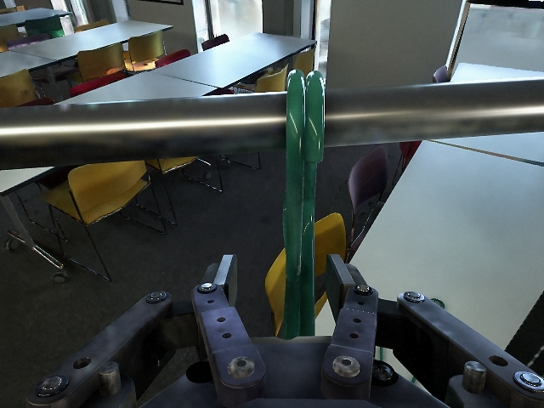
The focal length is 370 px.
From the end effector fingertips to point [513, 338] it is 26 centimeters.
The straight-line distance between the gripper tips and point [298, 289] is 2 centimeters.
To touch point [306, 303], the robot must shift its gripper 1 centimeter to the right, 2 centimeters down and 1 centimeter forward.
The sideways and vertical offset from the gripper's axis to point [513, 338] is 21 centimeters right and 11 centimeters down.
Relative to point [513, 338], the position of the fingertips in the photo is higher.
